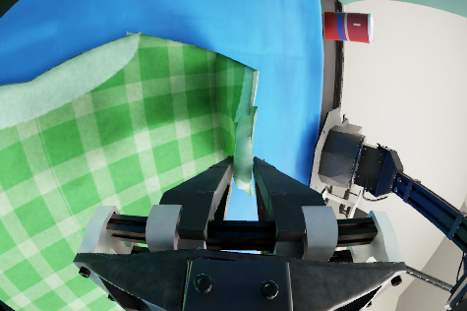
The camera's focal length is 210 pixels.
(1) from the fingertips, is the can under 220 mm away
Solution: No.
